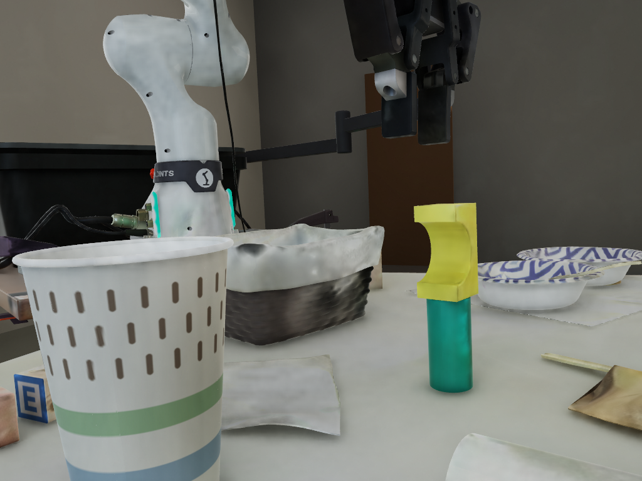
What depth does the camera see point (204, 478) at? A rough figure will do. Reply in plain English.
Answer: Point (204, 478) sits about 22 cm away.
Need depth of the white patterned paper cup seen at (158, 401) from the camera. A rough figure will do. Reply in plain English.
Answer: About 20 cm from the camera.
State how much farther from the camera the lined basket seen at (321, 273) is than the yellow block seen at (447, 254). A rough figure will do. Reply in plain English.
Answer: 14 cm behind.
Point (175, 245) and the white napkin seen at (319, 403): which one is nearer to the camera? Reply in plain English.
Answer: Point (175, 245) is in front.
From where this photo was taken, how far away is point (280, 399)? A rough figure will do. Reply in plain English.
Answer: Looks like 33 cm.
Need the closer of the wooden utensil seen at (563, 359) and point (452, 206) to the camera. Reply in plain English.
Answer: It's point (452, 206).
